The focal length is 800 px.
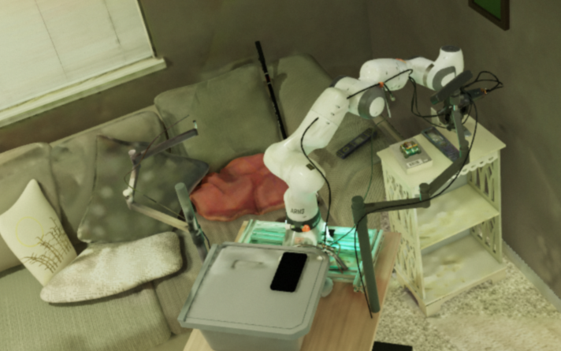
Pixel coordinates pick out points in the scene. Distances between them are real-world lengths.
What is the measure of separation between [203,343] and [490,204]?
1.42 metres

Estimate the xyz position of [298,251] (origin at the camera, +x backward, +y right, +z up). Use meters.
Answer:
(-2.610, 0.058, -0.248)

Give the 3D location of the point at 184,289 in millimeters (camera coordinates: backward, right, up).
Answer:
(-3344, -404, -482)

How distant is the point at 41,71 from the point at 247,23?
1038 mm

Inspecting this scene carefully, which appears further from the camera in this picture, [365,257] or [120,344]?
[120,344]

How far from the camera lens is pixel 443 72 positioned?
9.486ft

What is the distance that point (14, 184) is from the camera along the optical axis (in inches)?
136.91

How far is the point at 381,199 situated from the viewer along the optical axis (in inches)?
133.85

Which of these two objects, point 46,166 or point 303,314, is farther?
point 46,166

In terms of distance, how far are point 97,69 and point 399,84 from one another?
1709 millimetres

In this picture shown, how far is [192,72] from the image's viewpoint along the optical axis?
158.37 inches

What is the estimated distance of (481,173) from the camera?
10.987 ft

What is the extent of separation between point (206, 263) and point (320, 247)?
40.8 centimetres

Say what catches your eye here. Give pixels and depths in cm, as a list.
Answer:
- fuzzy pillow (129, 266): 336.8 cm
- gray container (284, 318): 239.8 cm
- cream patterned pillow (43, 256): 338.6 cm
- dark remote control (360, 143): 336.9 cm

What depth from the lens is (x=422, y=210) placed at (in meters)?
3.43

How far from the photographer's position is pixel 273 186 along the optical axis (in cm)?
363.5

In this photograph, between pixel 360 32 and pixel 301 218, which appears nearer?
pixel 301 218

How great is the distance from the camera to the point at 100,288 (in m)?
3.33
